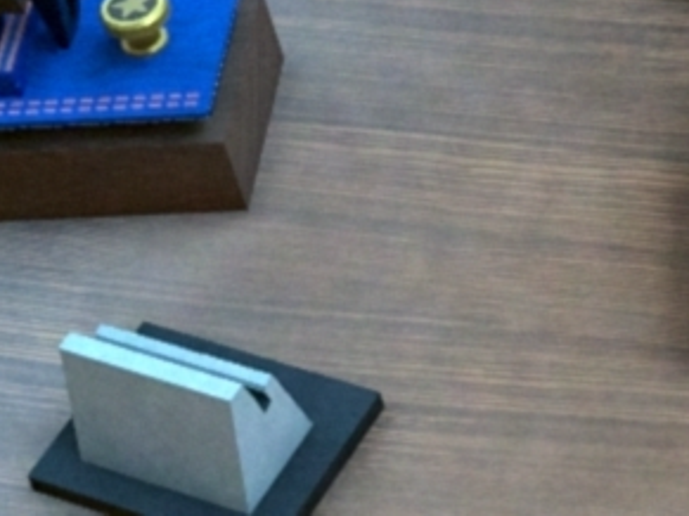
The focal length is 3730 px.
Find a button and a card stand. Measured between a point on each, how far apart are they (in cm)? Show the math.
Button: pixel (136, 29), depth ≈ 161.3 cm
Card stand: pixel (290, 448), depth ≈ 151.6 cm
Gap across the image ≈ 18.7 cm
Depth gap = 161.3 - 151.6 = 9.7 cm
Distance = √(gap across the image² + depth gap²) = √(18.7² + 9.7²) = 21.1 cm
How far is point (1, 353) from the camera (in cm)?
160.2
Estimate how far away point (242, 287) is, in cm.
160.6
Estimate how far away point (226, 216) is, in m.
1.64
